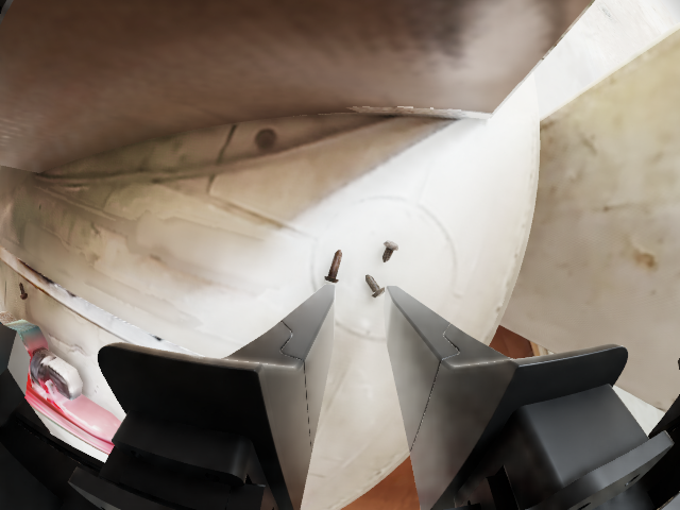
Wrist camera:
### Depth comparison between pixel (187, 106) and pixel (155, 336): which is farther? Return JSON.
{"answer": "pixel (155, 336)"}

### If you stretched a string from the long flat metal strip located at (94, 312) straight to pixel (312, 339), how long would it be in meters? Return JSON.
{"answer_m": 0.163}

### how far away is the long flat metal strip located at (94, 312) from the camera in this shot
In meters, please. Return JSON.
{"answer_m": 0.139}

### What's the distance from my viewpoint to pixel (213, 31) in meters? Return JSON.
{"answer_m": 0.063}

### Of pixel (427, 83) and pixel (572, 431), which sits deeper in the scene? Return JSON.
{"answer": "pixel (427, 83)"}

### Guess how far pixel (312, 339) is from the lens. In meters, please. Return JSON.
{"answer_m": 0.065}

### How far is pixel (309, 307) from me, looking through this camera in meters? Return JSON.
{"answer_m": 0.083}

